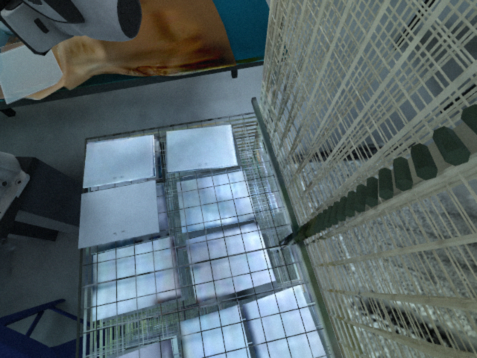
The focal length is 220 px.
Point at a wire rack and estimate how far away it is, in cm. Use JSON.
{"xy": [449, 171], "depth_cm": 19.4}
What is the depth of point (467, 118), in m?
0.160
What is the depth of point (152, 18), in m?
0.807
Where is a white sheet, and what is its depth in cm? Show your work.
Location: (118, 158)
Edges: (85, 165), (154, 156)
Span in the image = sqrt((154 - 85)**2 + (165 - 156)**2) = 70 px
Real span ~ 23.5 cm
Distance = focal length * real span / span in the image = 220 * 23.5 / 70 = 73.9 cm
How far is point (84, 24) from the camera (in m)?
0.352
